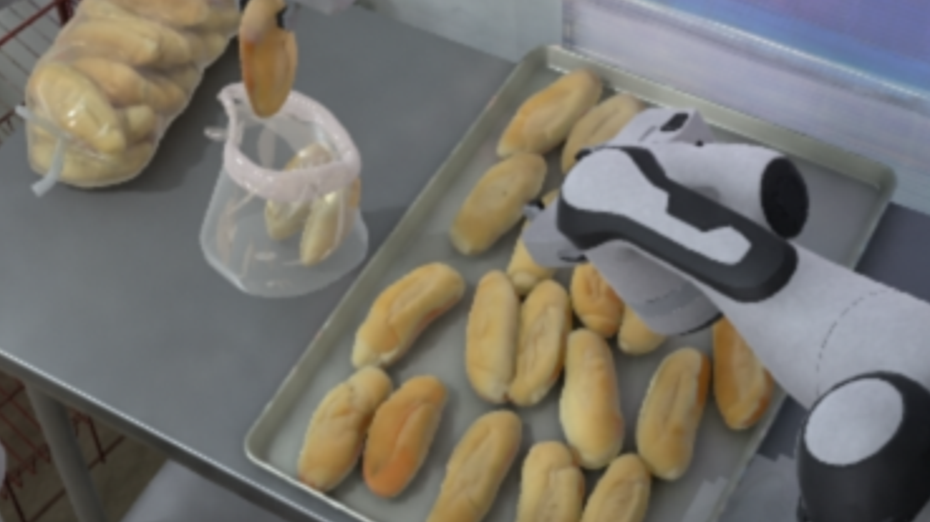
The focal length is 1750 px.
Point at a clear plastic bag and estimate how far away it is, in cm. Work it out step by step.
Pixel: (273, 240)
Edge pixels: (214, 188), (349, 194)
Size in pixels = sqrt((349 - 214)^2 + (194 - 188)^2) = 135 px
Actual size ≈ 15.3 cm
Depth = focal length * actual size / size in pixels = 1750 * 15.3 / 135 = 198.3 cm
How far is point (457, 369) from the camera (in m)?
1.849
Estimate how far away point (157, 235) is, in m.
2.025
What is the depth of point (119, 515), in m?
2.821
